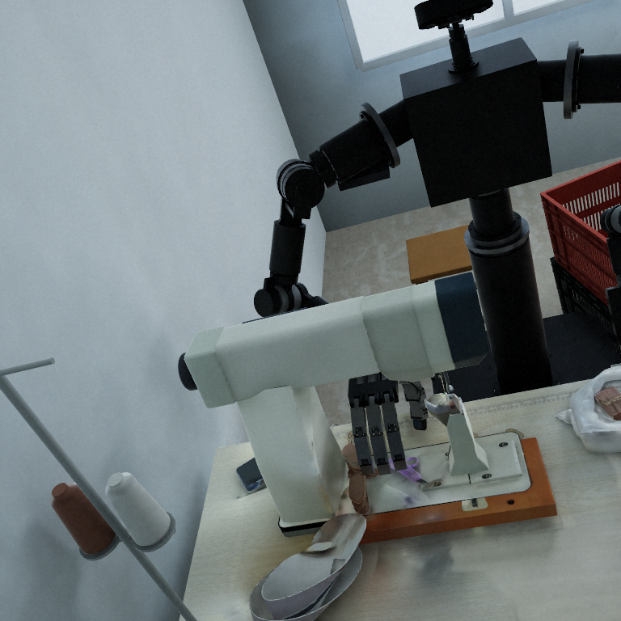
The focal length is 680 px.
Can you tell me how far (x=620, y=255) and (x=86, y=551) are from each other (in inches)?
53.05

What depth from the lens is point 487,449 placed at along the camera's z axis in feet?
4.67

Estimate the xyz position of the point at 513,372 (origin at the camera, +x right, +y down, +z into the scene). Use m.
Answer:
(0.585, 0.178, 1.951)

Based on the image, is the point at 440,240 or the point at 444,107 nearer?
the point at 444,107

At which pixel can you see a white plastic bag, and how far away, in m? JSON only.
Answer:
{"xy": [596, 420], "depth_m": 1.340}

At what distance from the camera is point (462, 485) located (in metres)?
1.36

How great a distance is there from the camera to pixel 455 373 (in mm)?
2211

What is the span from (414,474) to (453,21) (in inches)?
37.39

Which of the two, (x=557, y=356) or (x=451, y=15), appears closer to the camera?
(x=451, y=15)

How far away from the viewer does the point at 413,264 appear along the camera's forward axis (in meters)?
2.68

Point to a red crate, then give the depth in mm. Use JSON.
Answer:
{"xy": [588, 256], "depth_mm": 2381}

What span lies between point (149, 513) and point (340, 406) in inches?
71.73

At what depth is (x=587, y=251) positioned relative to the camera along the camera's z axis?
237.4 centimetres

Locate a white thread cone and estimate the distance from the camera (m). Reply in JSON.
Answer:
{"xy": [131, 499], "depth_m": 1.046}

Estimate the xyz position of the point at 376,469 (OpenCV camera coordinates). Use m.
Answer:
(0.144, 0.347, 1.481)

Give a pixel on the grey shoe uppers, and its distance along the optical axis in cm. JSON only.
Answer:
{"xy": [297, 596], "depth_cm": 119.7}

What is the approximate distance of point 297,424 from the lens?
1.31 m

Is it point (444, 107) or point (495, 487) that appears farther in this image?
point (444, 107)

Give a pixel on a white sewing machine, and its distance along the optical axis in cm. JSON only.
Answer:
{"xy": [308, 465], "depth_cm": 132.9}

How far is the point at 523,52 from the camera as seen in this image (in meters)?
1.47

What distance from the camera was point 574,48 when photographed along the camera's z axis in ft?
4.72

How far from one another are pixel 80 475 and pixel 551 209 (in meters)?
1.99
